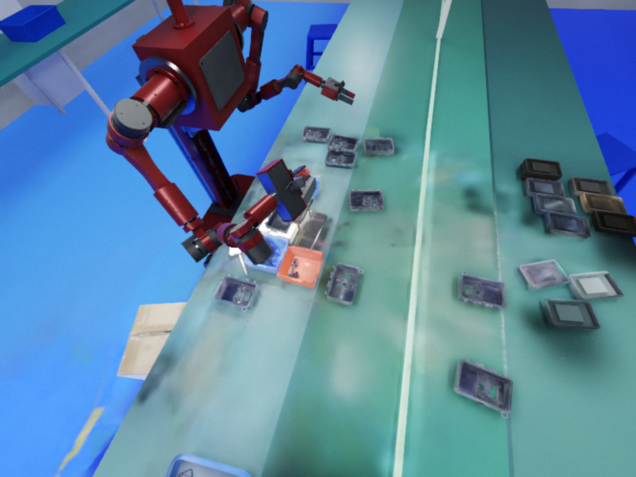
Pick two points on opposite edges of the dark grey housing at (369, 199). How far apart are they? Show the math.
Actual size: about 14.3 cm
Edges: (349, 199), (383, 199)
Size in pixels = 383 - 349 = 34 px
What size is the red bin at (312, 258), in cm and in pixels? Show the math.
Actual size: about 13.5 cm
Edges: (295, 283), (305, 247)
Size in pixels = sqrt((305 - 295)^2 + (283 - 247)^2) = 37 px
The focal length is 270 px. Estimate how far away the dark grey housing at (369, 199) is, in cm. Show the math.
Distance from the camera = focal length * actual size / size in pixels = 270 * 14.3 / 34 = 113.6 cm
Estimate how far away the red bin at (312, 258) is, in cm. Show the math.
Distance from the camera = focal length * actual size / size in pixels = 270 * 13.5 / 37 = 98.5 cm
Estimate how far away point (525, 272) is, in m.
0.938
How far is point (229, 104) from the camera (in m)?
1.032
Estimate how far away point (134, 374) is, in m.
1.248
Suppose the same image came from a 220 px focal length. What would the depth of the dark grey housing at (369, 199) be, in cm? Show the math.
Distance from the camera = focal length * actual size / size in pixels = 220 * 14.3 / 34 = 92.5 cm
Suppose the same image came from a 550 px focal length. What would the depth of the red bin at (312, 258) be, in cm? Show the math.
Distance from the camera = focal length * actual size / size in pixels = 550 * 13.5 / 37 = 200.7 cm
